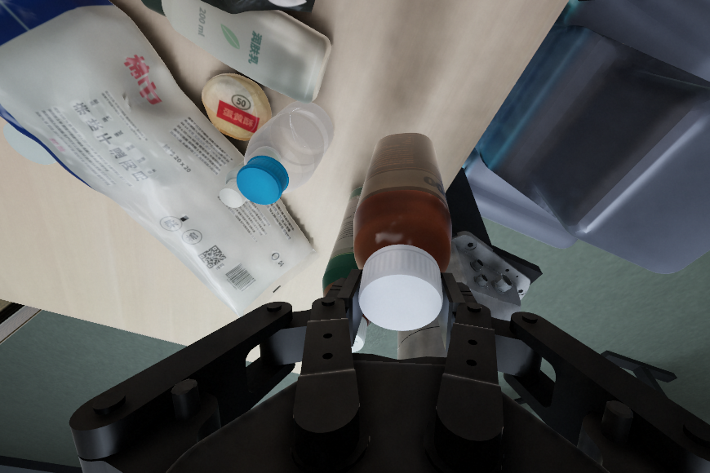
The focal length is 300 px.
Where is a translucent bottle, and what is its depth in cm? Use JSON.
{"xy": [255, 51], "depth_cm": 27.3}
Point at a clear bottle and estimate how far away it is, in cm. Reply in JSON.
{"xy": [301, 130], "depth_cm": 26.7}
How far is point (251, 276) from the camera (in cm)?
39.5
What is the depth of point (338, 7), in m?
0.283
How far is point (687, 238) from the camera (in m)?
0.393
